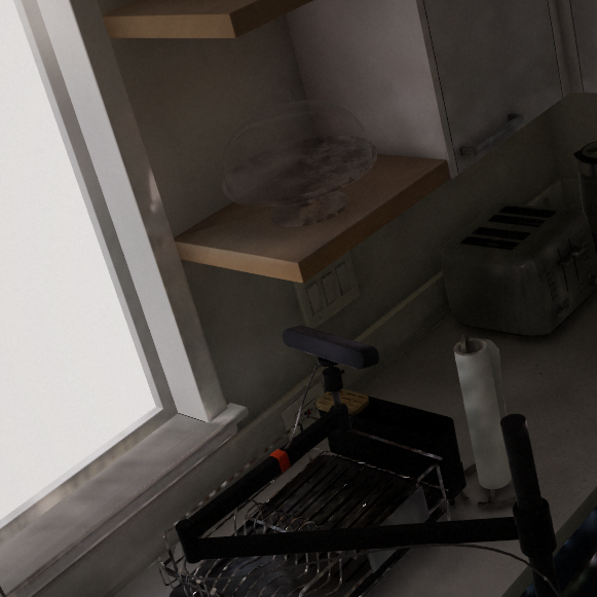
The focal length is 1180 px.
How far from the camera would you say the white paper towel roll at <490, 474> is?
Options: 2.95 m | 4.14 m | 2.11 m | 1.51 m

2.11 m

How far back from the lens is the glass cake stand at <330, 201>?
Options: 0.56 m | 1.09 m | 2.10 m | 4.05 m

2.10 m

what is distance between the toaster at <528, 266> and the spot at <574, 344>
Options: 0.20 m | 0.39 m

0.20 m

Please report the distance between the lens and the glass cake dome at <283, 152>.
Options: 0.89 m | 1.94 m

1.94 m

